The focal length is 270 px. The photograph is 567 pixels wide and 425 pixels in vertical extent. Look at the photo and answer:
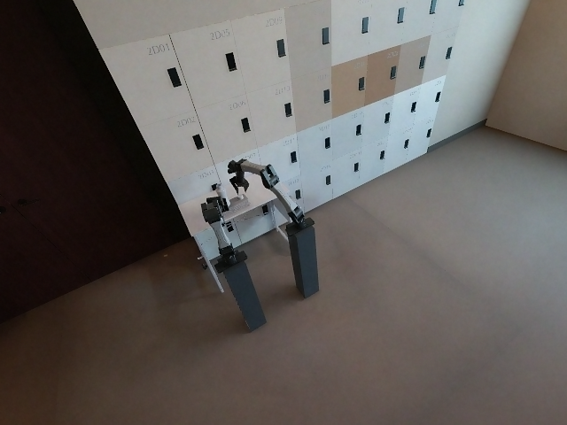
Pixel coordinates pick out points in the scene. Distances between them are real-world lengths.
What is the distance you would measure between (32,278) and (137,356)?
48.55 inches

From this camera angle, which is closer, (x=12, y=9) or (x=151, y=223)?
(x=12, y=9)

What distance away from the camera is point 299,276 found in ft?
6.846

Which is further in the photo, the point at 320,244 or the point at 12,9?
the point at 320,244

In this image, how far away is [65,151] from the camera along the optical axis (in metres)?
1.991

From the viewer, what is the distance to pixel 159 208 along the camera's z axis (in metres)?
2.603

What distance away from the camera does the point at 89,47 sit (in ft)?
5.751

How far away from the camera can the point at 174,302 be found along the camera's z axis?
7.815 ft

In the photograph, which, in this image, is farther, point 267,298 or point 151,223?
point 151,223

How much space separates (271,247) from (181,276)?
2.961 feet

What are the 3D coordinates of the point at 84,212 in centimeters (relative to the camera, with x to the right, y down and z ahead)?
(-167.7, 0.4, 228.8)

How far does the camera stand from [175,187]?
2073mm

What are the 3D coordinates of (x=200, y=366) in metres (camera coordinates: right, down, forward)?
(-0.598, 1.110, 1.960)

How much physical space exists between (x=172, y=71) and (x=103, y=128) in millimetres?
811

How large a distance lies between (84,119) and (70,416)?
2042mm

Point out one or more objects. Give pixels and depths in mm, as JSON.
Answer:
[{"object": "locker door", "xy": [186, 157], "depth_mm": 1987}, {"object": "grey plastic basket", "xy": [244, 204], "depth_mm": 2004}]

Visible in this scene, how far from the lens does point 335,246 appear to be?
2.616m

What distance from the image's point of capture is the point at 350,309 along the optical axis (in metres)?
2.132
